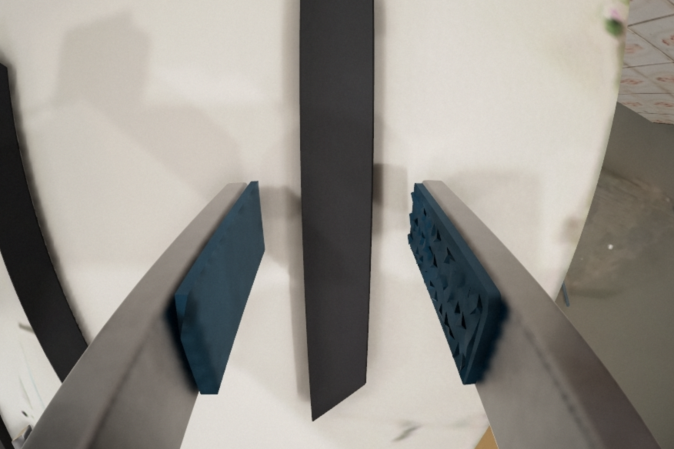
L/R offset from the fingertips to point (168, 134) = Left by 5.1 cm
L/R offset from the fingertips to point (533, 261) = Right by 6.9 cm
gripper-frame up/down to point (533, 261) = Down by 2.0 cm
fingers to point (533, 261) forward along the gripper's axis = 0.9 cm
